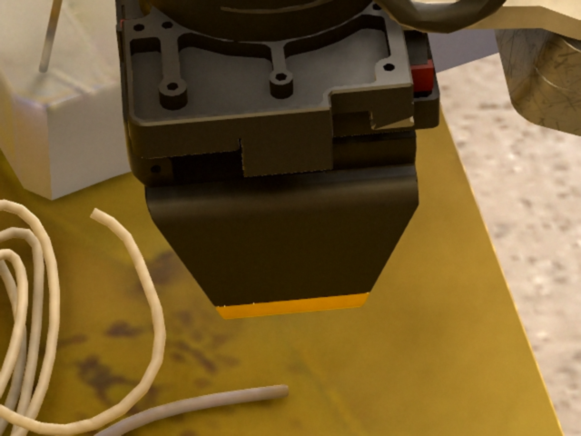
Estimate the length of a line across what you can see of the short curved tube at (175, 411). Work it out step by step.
True span: about 5.0 cm
Endpoints: (106, 428), (286, 386)
Apparent span = sqrt((286 - 106)^2 + (428 - 386)^2) = 185 px
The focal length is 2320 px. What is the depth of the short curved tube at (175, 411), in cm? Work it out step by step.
Depth = focal length * true span / apparent span = 2320 * 5.0 / 185 = 62.7 cm
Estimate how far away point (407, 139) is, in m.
0.51
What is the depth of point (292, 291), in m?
0.53
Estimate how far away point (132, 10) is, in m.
0.51
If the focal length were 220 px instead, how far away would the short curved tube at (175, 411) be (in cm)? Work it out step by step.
Depth = focal length * true span / apparent span = 220 * 5.0 / 185 = 5.9 cm
